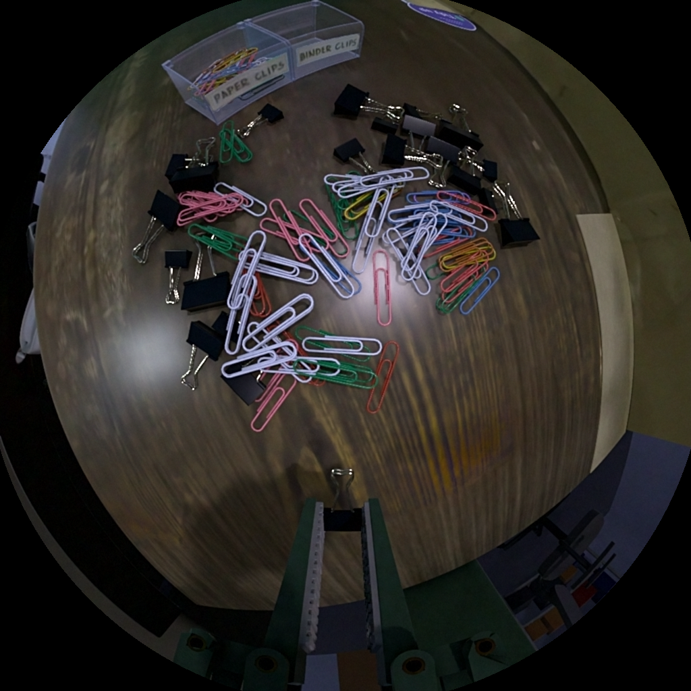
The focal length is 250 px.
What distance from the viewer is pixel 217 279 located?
13.4 centimetres

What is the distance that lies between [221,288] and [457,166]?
0.608ft

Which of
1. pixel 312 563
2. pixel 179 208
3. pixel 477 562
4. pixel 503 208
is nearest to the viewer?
pixel 312 563

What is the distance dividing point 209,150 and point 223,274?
0.109 metres

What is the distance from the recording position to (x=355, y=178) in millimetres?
131

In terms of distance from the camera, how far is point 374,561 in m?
0.065

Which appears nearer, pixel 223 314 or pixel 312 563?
pixel 312 563

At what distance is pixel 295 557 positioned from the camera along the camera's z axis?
65mm

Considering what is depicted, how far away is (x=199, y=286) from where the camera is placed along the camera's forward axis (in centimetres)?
13.3

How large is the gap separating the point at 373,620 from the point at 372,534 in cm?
3.7

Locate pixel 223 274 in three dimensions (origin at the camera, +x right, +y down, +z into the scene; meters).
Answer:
(-0.074, -0.043, 0.133)

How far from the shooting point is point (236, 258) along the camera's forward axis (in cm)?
13.8

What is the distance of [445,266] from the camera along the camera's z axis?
0.480 feet

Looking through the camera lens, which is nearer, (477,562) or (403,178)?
(403,178)

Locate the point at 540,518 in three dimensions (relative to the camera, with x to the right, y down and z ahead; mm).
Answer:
(1183, 1052, 912)

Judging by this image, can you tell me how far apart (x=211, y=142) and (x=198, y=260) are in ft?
0.344

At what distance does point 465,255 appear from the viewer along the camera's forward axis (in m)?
0.149

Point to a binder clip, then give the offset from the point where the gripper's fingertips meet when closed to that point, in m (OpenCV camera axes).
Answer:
[354,522], offset (0.006, 0.000, -0.002)
